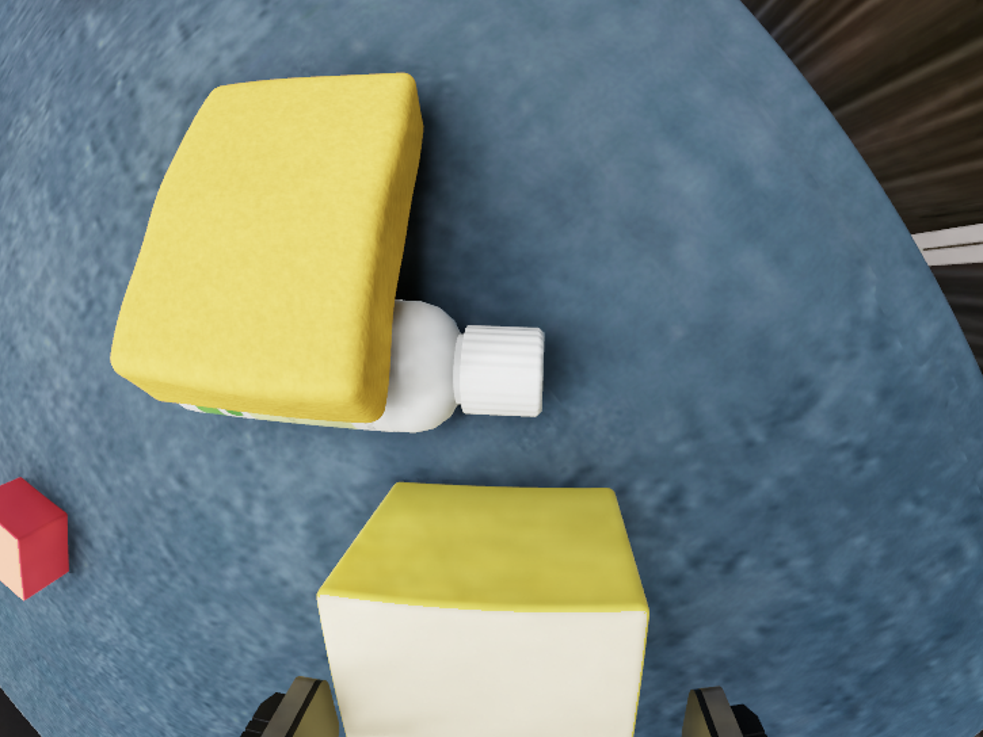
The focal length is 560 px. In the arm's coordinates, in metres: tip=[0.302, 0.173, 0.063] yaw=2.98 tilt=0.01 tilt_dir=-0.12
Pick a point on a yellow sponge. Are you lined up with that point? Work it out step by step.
Yellow sponge: at (217, 289)
Going straight down, the gripper lands at: (520, 576)
Gap right in the picture ≈ -0.065 m
Gap up in the picture ≈ 0.100 m
Picture right, in the arm's axes = (cos(yaw), sin(yaw)) = (cos(2.98), sin(2.98)) = (-0.987, 0.161)
Picture up, in the arm's axes = (-sin(yaw), cos(yaw)) = (-0.161, -0.987)
Move = gap right × picture right + gap up × picture up = -0.065 × (-0.987, 0.161) + 0.100 × (-0.161, -0.987) = (0.048, -0.109) m
Goal = tip + move = (0.302, 0.173) + (0.048, -0.109) = (0.350, 0.064) m
Length of the move = √(0.048² + (-0.109)²) = 0.119 m
Lined up (within 0.02 m)? 0.119 ≥ 0.02, so no
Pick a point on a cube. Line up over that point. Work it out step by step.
Cube: at (37, 557)
Going straight down, the gripper lands at: (520, 576)
Gap right in the picture ≈ -0.214 m
Gap up in the picture ≈ -0.017 m (as if seen from straight overhead; perspective puts the point's pixel above the landing spot)
Picture right, in the arm's axes = (cos(yaw), sin(yaw)) = (cos(2.98), sin(2.98)) = (-0.987, 0.161)
Picture up, in the arm's axes = (-sin(yaw), cos(yaw)) = (-0.161, -0.987)
Move = gap right × picture right + gap up × picture up = -0.214 × (-0.987, 0.161) + (-0.017) × (-0.161, -0.987) = (0.214, -0.018) m
Goal = tip + move = (0.302, 0.173) + (0.214, -0.018) = (0.516, 0.155) m
Length of the move = √(0.214² + (-0.018)²) = 0.215 m
Lined up already (within 0.02 m)? 0.215 ≥ 0.02, so no
